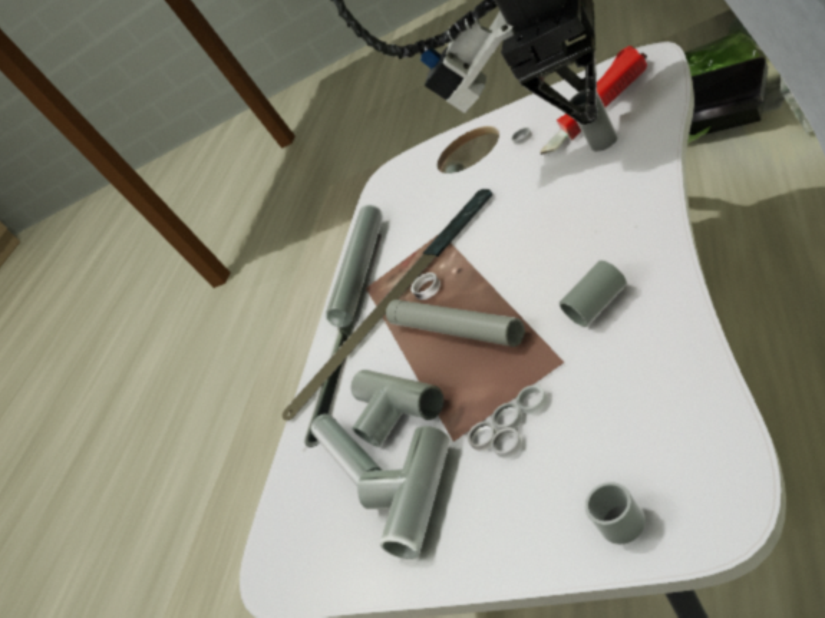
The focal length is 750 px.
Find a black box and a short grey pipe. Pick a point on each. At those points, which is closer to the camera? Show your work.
Black box: at (738, 92), depth ≈ 93.4 cm
Short grey pipe: at (633, 526), depth ≈ 40.2 cm
Depths: 40.2 < 93.4
Closer to the camera: short grey pipe
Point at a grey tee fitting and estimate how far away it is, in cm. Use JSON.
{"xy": [401, 528], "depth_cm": 47.2}
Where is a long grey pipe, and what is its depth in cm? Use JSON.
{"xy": [346, 291], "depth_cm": 70.9}
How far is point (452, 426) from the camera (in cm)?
54.2
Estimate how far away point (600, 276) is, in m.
0.527
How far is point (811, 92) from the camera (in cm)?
29.6
